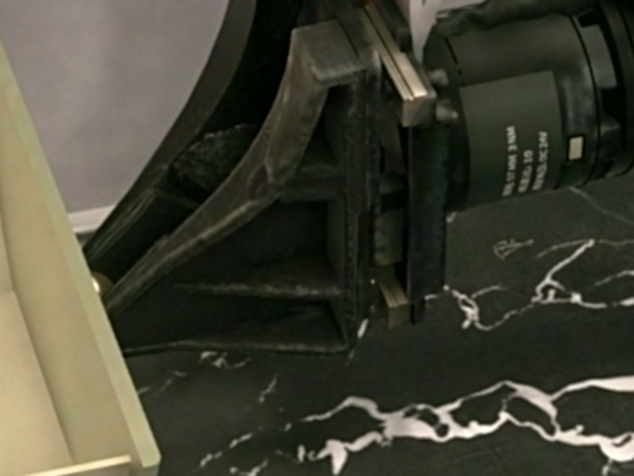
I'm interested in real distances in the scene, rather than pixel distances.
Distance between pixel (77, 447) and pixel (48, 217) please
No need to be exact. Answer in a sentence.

Taking depth into account, pixel (77, 447) and pixel (48, 217) are 6 cm apart.

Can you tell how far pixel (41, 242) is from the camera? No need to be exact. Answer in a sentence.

The picture puts pixel (41, 242) at a depth of 51 cm.

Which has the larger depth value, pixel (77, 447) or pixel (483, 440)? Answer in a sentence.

Between pixel (77, 447) and pixel (483, 440), the greater distance from the camera belongs to pixel (483, 440).

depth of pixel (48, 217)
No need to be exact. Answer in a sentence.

Seen from the camera, pixel (48, 217) lies at a depth of 50 cm.

